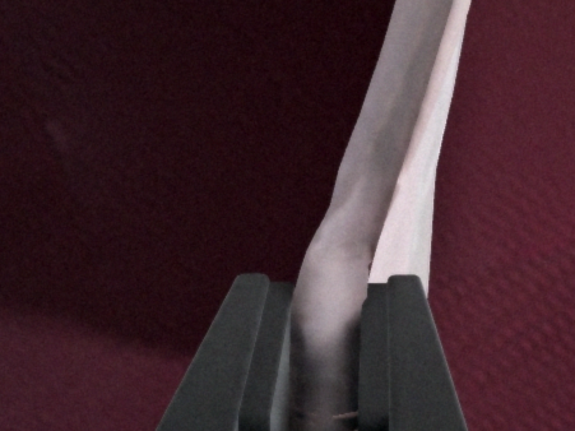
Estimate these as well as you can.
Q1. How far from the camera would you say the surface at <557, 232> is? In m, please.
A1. 0.299 meters from the camera.

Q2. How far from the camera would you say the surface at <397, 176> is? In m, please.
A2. 0.165 meters from the camera.

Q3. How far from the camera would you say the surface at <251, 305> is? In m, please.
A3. 0.159 meters from the camera.

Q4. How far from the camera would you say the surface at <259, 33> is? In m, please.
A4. 0.292 meters from the camera.

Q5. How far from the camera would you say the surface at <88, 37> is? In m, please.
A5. 0.295 meters from the camera.

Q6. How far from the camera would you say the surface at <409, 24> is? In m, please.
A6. 0.176 meters from the camera.

